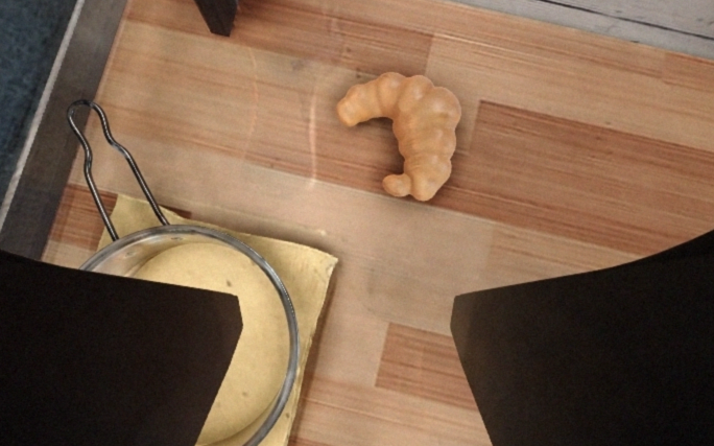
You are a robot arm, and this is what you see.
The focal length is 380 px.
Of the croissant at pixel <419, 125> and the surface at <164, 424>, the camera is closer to the surface at <164, 424>.
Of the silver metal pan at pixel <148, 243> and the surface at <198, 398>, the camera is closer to the surface at <198, 398>.
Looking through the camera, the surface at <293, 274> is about 0.173m away.
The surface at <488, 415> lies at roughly 0.080m from the camera.
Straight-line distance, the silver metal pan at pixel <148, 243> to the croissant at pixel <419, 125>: 0.126m.
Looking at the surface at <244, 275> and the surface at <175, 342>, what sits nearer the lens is the surface at <175, 342>.
